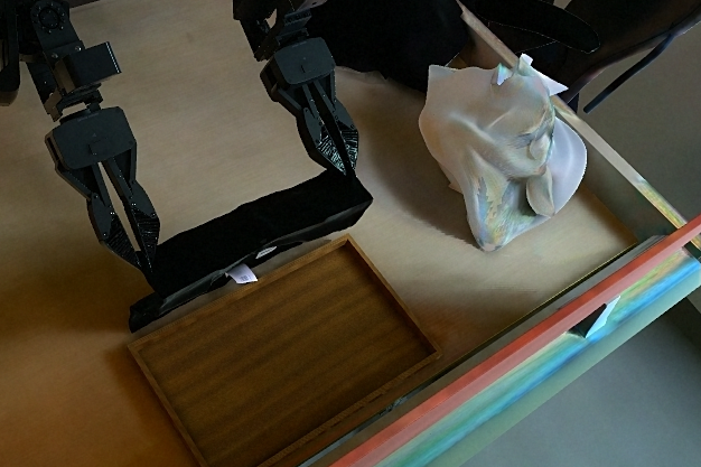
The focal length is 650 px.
Looking at the white plastic bag and the wooden tray wall located at x=162, y=403, the one further back is the white plastic bag.
At its longest, the white plastic bag measures roughly 281 mm.
